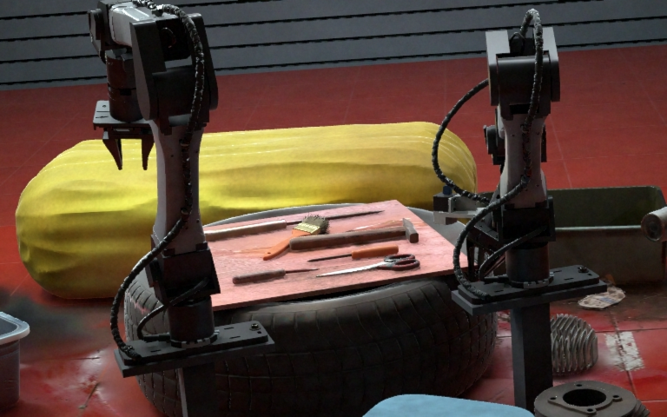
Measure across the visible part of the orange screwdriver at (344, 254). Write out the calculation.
Physical size: about 14.5 cm
Opposite edges: (309, 259), (398, 248)
Apparent size = sqrt((398 - 309)^2 + (259 - 248)^2) = 90 px
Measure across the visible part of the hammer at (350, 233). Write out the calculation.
Physical size: about 20.1 cm
Opposite edges: (294, 237), (415, 230)
Apparent size = sqrt((415 - 294)^2 + (237 - 230)^2) = 121 px
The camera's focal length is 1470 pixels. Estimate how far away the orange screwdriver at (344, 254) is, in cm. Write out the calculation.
Distance = focal length * physical size / apparent size = 1470 * 14.5 / 90 = 236.8 cm
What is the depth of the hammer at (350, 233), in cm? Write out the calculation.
Distance = focal length * physical size / apparent size = 1470 * 20.1 / 121 = 244.2 cm
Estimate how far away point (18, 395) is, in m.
2.487
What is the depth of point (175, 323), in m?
1.989
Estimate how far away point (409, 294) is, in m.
2.228
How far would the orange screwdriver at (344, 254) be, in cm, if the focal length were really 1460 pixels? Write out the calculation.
Distance = focal length * physical size / apparent size = 1460 * 14.5 / 90 = 235.2 cm
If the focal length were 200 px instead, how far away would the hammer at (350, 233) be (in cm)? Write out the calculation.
Distance = focal length * physical size / apparent size = 200 * 20.1 / 121 = 33.2 cm
